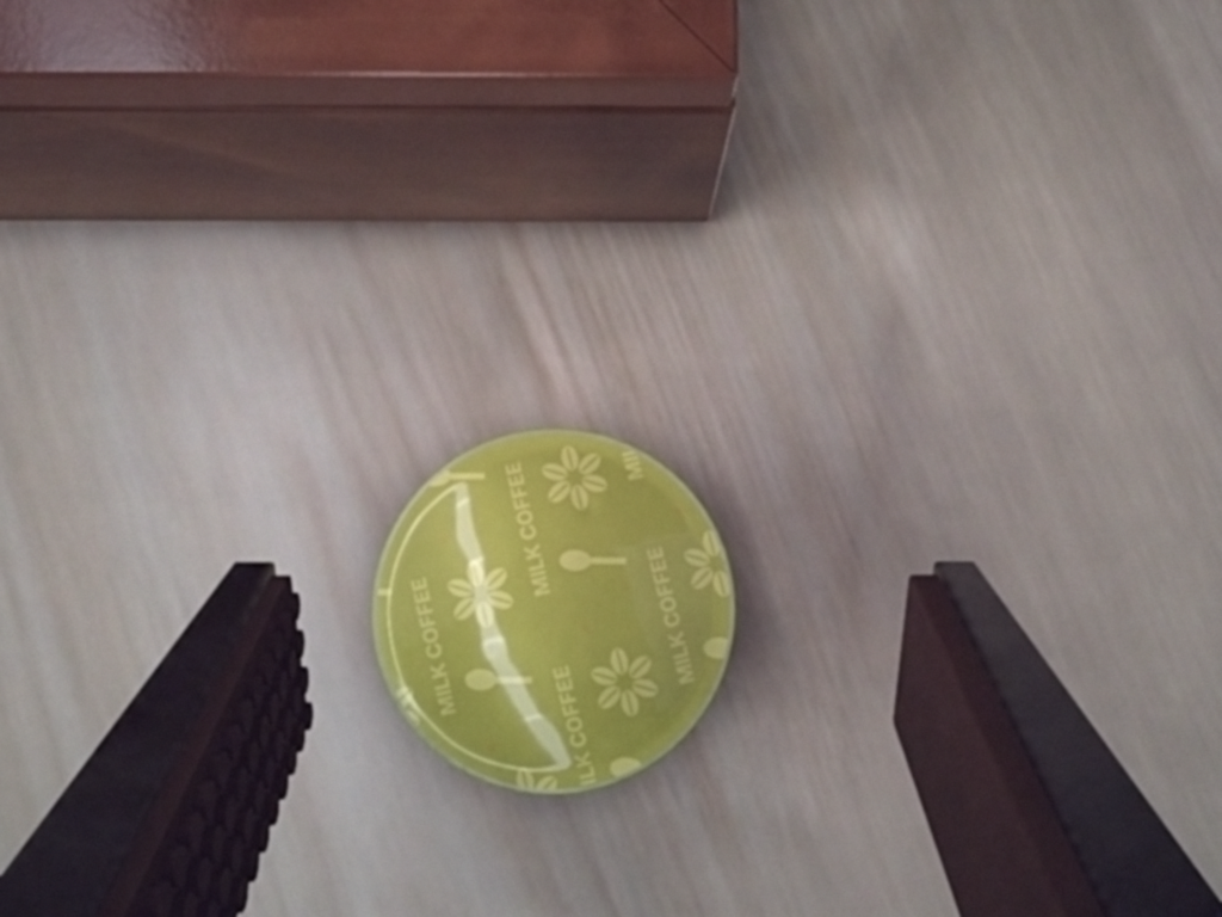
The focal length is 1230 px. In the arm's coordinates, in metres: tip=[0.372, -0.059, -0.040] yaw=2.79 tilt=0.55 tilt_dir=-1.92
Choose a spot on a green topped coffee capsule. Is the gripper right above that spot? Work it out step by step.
Green topped coffee capsule: pixel (501, 588)
Where the gripper would land: (606, 612)
Error right in the image ≈ -0.015 m
Error up in the image ≈ 0.003 m
Image right, in the arm's axes = (cos(yaw), sin(yaw)) = (cos(2.79), sin(2.79)) = (-0.939, 0.344)
Image up, in the arm's axes = (-sin(yaw), cos(yaw)) = (-0.344, -0.939)
Move = error right × image right + error up × image up = -0.015 × (-0.939, 0.344) + 0.003 × (-0.344, -0.939) = (0.013, -0.008) m
Target = tip + move = (0.372, -0.059) + (0.013, -0.008) = (0.385, -0.067) m
Distance to move = √(0.013² + (-0.008)²) = 0.015 m
Lined up (within 0.02 m)? 0.015 < 0.02, so yes
